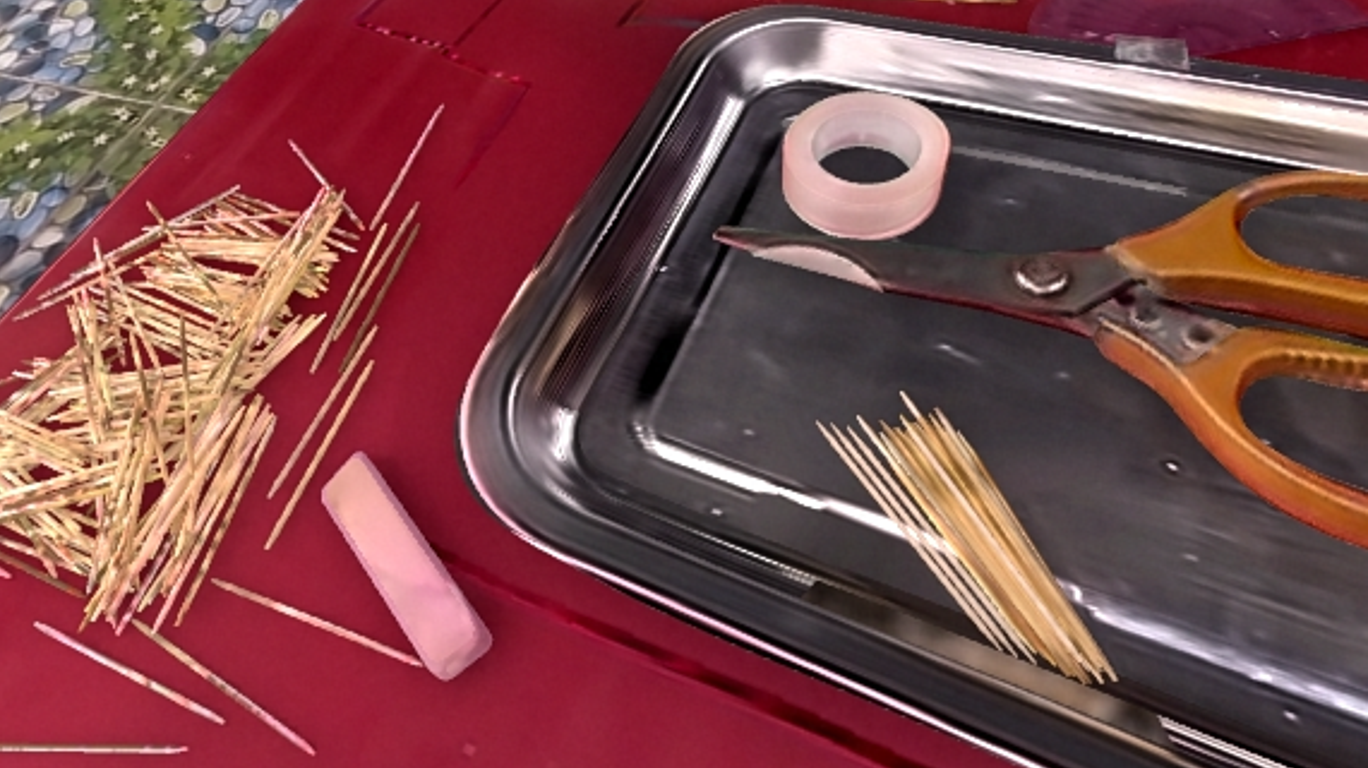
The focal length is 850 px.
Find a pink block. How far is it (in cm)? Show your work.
Pixel: (459, 639)
Opposite edges: (374, 585), (431, 547)
Apparent span = √((431 − 374)² + (585 − 547)²) = 69 px
Actual span ≈ 1.6 cm
Depth = focal length × actual span ÷ apparent span = 850 × 1.6 ÷ 69 = 19.7 cm
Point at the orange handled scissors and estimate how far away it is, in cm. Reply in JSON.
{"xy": [1191, 354], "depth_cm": 20.6}
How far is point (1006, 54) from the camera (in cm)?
26.9
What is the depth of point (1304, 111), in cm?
24.0
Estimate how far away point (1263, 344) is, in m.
0.199
